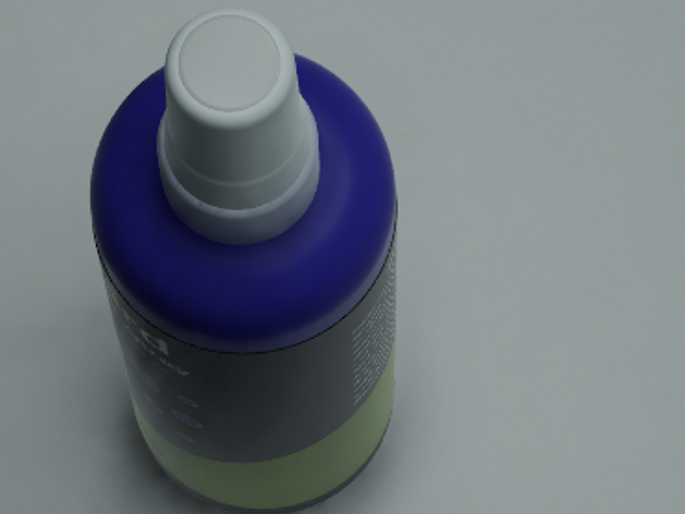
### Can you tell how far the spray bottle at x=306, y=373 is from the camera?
Around 0.681m

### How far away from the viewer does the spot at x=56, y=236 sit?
Around 0.794m

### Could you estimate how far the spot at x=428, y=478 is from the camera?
Around 0.780m

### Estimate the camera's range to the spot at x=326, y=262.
Around 0.648m

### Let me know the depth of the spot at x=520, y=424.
Around 0.783m

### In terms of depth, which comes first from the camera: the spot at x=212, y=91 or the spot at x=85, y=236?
The spot at x=212, y=91

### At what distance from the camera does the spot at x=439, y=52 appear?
Around 0.804m

